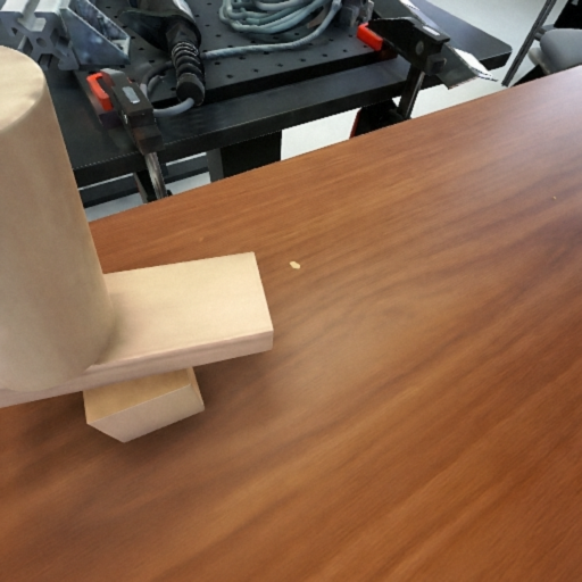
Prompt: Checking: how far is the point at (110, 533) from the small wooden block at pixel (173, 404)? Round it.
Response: The distance from the point at (110, 533) to the small wooden block at pixel (173, 404) is 4 cm.

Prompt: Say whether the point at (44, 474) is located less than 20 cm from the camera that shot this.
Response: yes

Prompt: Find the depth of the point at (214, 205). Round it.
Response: The estimated depth of the point at (214, 205) from the camera is 18 cm.

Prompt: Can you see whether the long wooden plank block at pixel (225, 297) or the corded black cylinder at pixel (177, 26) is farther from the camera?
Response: Of the long wooden plank block at pixel (225, 297) and the corded black cylinder at pixel (177, 26), the one with the larger depth is the corded black cylinder.

